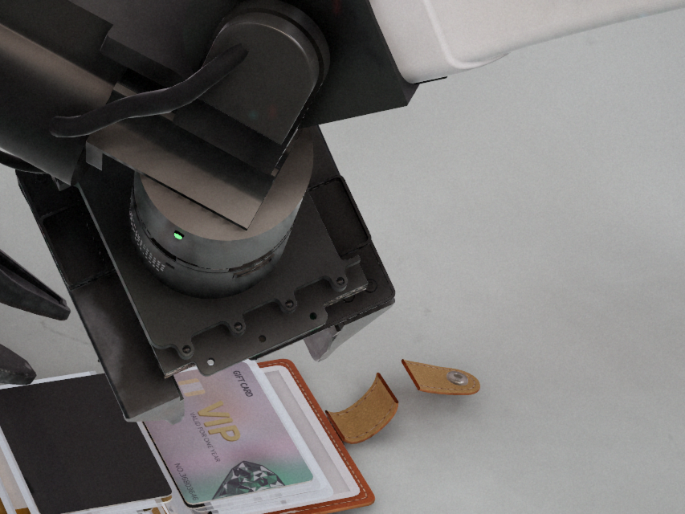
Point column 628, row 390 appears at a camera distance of 1263 mm.
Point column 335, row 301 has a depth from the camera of 1050 mm.
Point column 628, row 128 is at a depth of 1447 mm.
